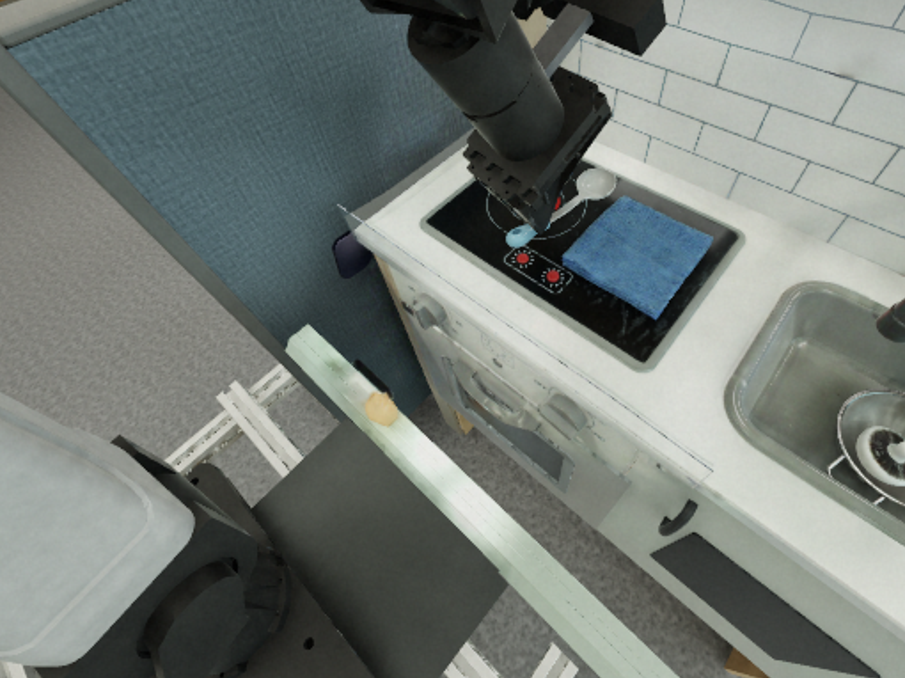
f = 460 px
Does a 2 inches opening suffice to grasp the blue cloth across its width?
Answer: no
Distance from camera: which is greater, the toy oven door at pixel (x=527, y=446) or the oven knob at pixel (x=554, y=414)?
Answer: the toy oven door
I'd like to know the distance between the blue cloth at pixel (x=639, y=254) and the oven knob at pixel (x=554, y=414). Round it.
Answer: 7 inches
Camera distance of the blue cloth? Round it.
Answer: 17 inches
